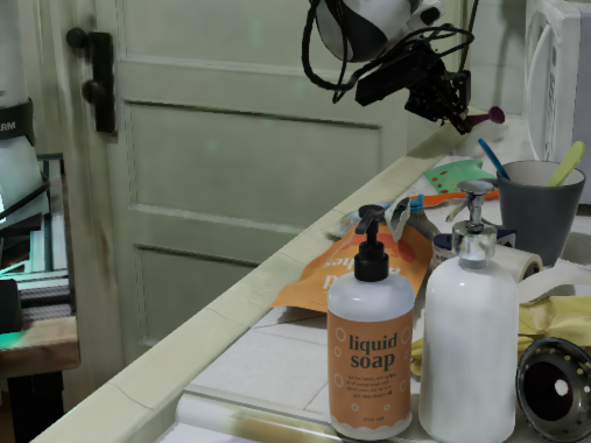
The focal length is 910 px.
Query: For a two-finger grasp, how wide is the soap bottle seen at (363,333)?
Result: The breadth of the soap bottle seen at (363,333) is about 6.3 centimeters.
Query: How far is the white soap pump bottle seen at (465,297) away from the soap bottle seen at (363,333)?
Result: The vector from the white soap pump bottle seen at (465,297) to the soap bottle seen at (363,333) has a length of 7.9 centimeters.
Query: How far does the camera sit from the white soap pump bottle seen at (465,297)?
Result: The distance between the camera and the white soap pump bottle seen at (465,297) comes out to 65.4 centimeters.
